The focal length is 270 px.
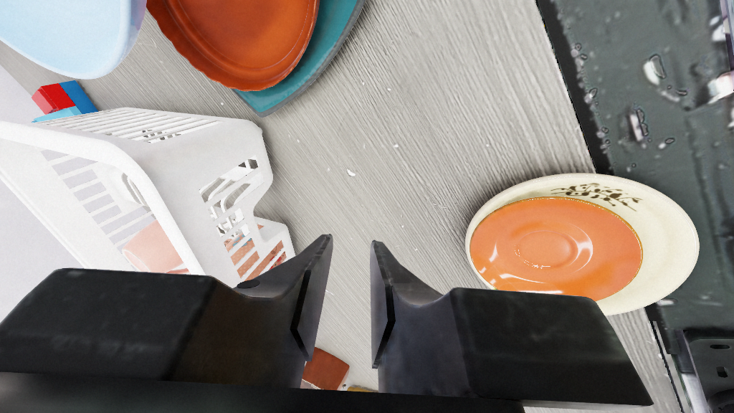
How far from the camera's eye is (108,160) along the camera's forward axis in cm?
17.6

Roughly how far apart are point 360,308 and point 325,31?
377mm

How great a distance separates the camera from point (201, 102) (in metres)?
0.32

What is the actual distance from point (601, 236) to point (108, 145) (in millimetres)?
354

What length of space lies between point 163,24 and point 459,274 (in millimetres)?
380

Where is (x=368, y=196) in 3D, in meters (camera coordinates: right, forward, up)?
(0.001, 0.298, 0.012)

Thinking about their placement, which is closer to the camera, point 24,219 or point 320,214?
point 320,214

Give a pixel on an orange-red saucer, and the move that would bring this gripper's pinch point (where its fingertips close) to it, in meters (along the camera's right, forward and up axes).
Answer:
(600, 264), offset (0.201, 0.078, -0.033)

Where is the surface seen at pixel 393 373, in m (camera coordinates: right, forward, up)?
(0.008, 0.077, -0.048)

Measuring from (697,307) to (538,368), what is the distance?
321 millimetres

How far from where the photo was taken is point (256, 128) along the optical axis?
284 mm

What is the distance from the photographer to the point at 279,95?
0.804ft

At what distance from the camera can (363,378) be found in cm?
59.0

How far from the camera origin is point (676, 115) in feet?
0.54

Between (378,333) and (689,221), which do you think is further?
(689,221)

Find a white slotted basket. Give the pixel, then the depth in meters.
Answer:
[175,197], 0.209 meters

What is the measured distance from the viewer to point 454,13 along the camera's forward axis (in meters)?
0.18

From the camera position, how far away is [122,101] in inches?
15.08

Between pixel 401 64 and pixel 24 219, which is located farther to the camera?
pixel 24 219
